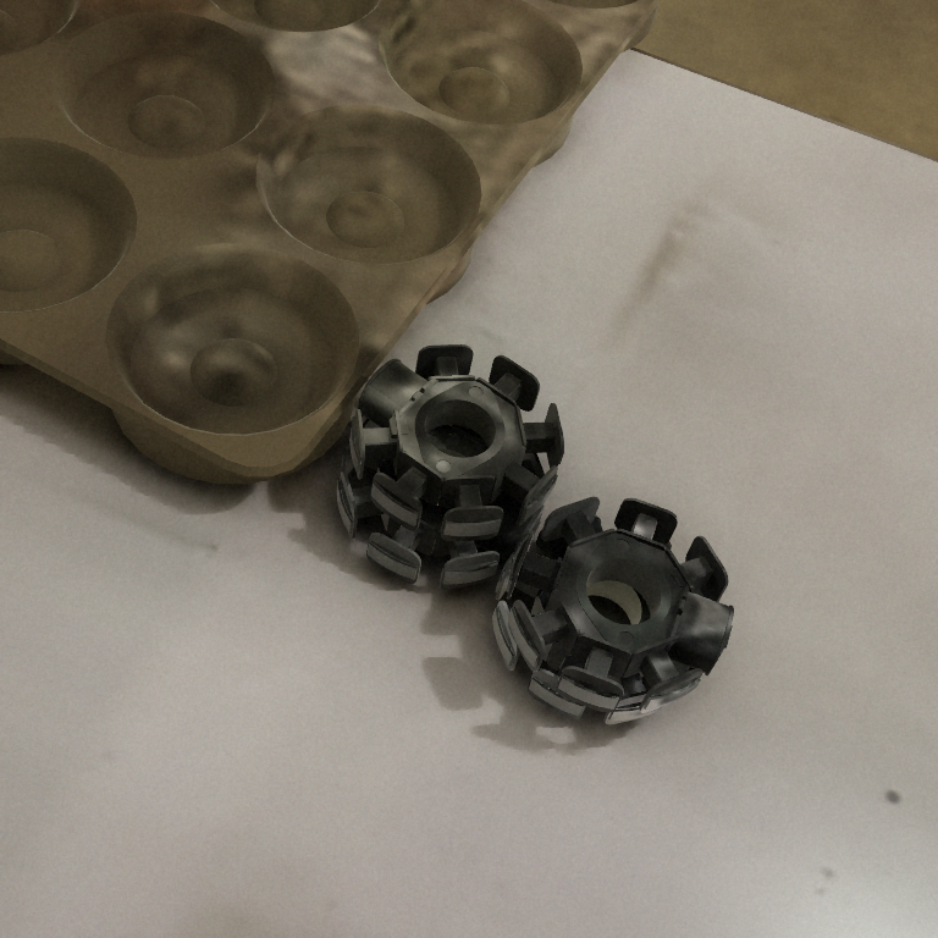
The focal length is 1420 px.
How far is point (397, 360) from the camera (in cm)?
59.1
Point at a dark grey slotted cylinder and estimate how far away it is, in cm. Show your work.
Position in the image: (393, 409)
Edges: (355, 413), (556, 472)
Size in the image = sqrt((556 - 355)**2 + (472 - 413)**2) = 209 px
Actual size ~ 9.0 cm
Distance = focal length * actual size / size in the image = 1420 * 9.0 / 209 = 61.1 cm
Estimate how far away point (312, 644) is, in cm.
55.9
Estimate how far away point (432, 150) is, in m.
0.697
